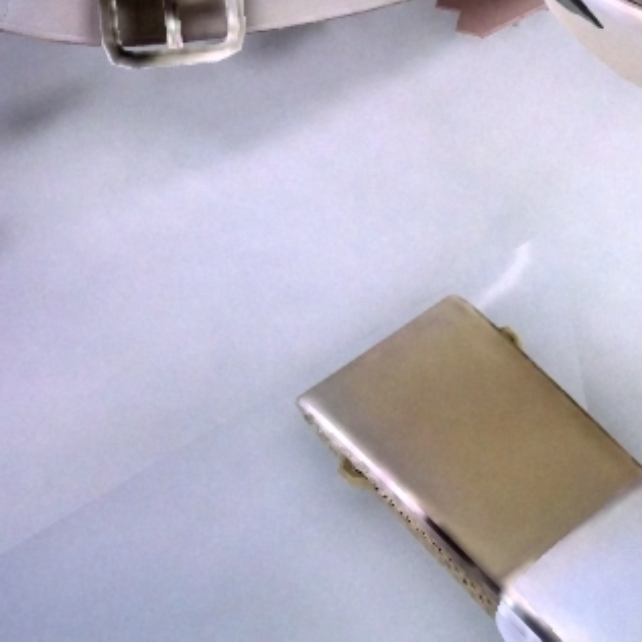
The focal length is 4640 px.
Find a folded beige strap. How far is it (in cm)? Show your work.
Location: (541, 539)
Endpoints: (479, 605), (626, 451)
Size in the image = √((626 - 479)² + (605 - 451)²) = 213 px
Real size ≈ 5.0 cm
Depth = focal length · real size / size in the image = 4640 · 5.0 / 213 = 108.9 cm
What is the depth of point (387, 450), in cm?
106.3
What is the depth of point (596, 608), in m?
1.022
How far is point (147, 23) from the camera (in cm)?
108.5
